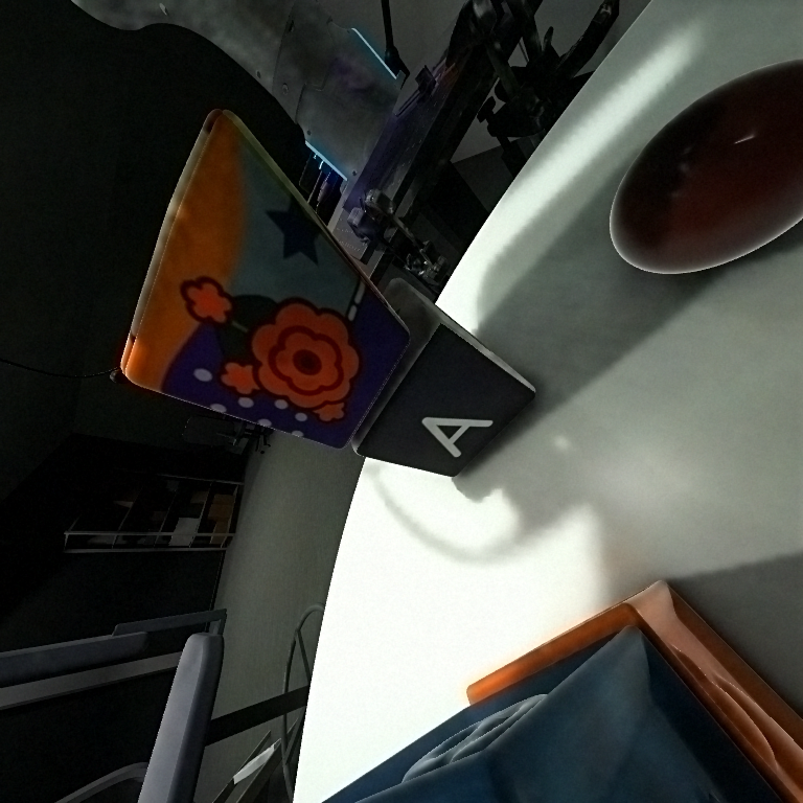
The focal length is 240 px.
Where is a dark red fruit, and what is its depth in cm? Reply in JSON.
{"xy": [711, 213], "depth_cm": 7.3}
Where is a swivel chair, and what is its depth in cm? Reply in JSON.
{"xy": [185, 694], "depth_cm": 66.8}
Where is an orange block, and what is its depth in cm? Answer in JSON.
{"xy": [701, 658], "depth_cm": 6.1}
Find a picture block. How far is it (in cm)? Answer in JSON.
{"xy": [253, 334], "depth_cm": 7.3}
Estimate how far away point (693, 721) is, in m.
0.039
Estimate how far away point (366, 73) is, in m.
0.337
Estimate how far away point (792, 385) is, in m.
0.076
